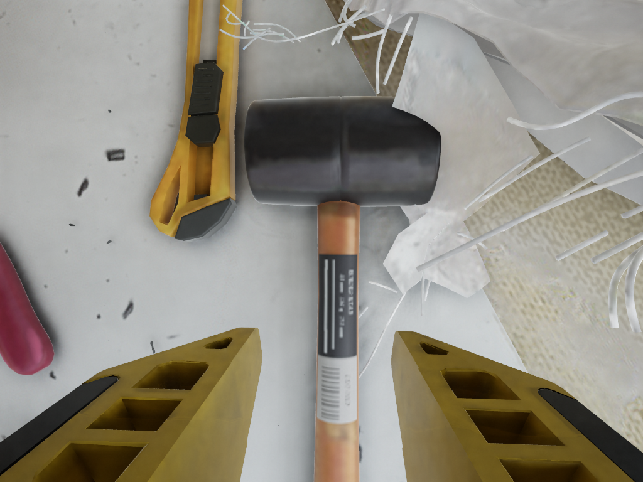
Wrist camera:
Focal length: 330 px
For the surface at 64,141 versus the surface at 326,368, closer to the camera is the surface at 326,368.
Going straight from the surface at 64,141 to the black rubber mallet near 325,145 covers 0.145 m.
The estimated distance from the surface at 310,147 to the surface at 123,47 is 0.130 m.
The black rubber mallet near 325,145 is at a depth of 0.121 m.
Going straight from the surface at 316,167 to the surface at 217,58 covers 0.083 m.
The surface at 316,167 appears at a camera distance of 0.123 m.
Seen from the camera, of the surface at 217,58 and the surface at 310,147 the further one is the surface at 217,58.
Measured point to point, the surface at 272,319 and the surface at 326,368 are 0.039 m apart.
